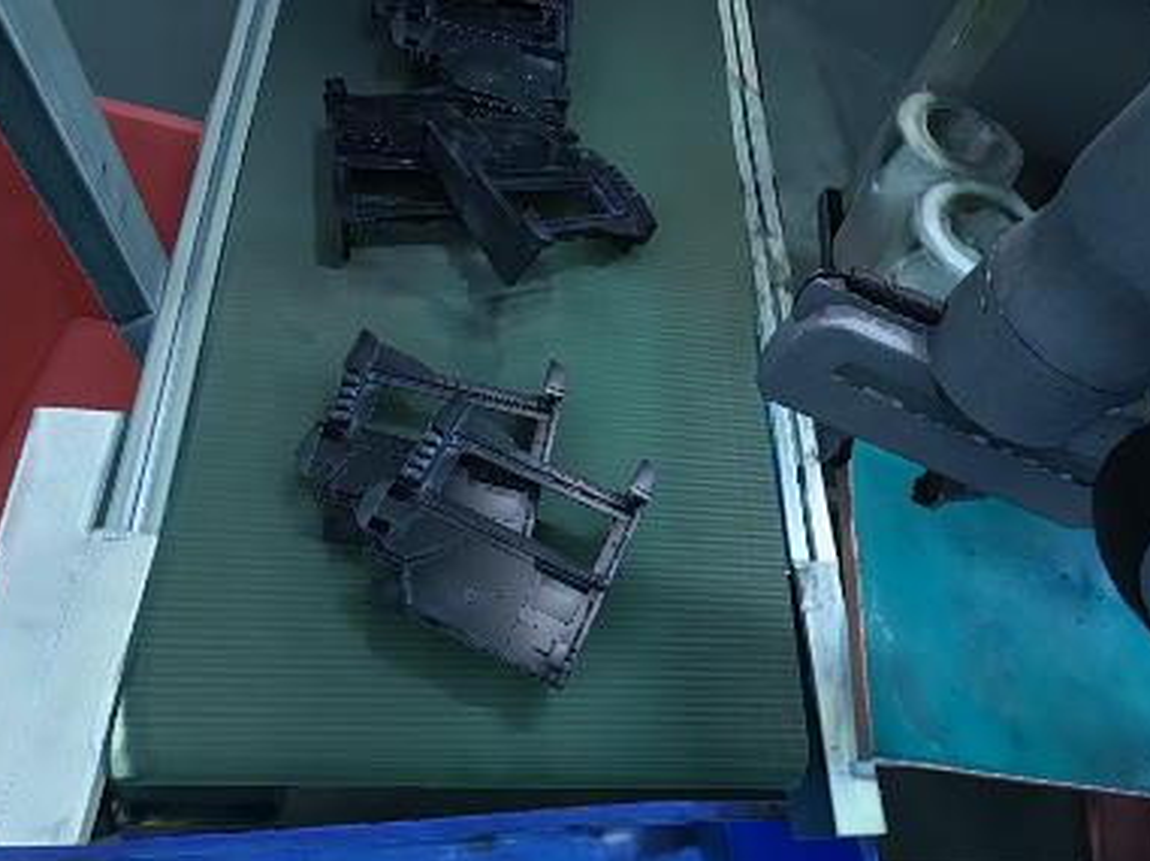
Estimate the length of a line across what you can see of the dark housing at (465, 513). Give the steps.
Physical span: about 17.6 cm
Edge pixels: (386, 477), (612, 579)
Span in the image = sqrt((612 - 386)^2 + (579 - 477)^2) = 248 px
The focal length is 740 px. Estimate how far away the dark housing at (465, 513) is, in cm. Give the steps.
Depth = focal length * physical span / span in the image = 740 * 17.6 / 248 = 52.5 cm
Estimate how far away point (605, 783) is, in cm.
55.4
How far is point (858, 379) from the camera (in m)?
0.370
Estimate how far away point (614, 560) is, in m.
0.520
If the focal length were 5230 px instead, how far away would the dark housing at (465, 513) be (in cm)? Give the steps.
Depth = focal length * physical span / span in the image = 5230 * 17.6 / 248 = 371.2 cm
